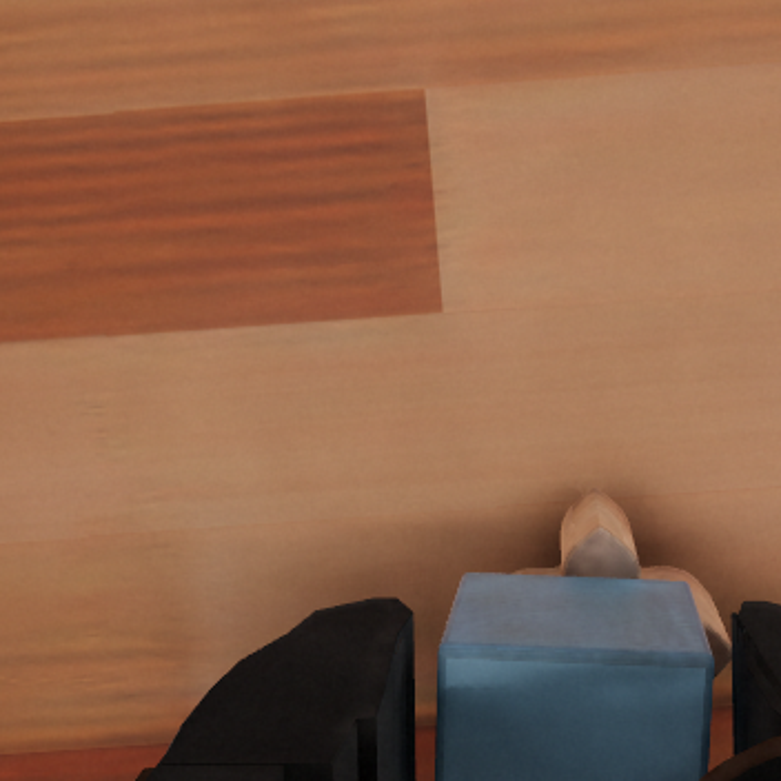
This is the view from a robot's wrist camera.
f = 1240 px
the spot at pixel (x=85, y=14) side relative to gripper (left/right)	Left
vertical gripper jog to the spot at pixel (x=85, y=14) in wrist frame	3 in up
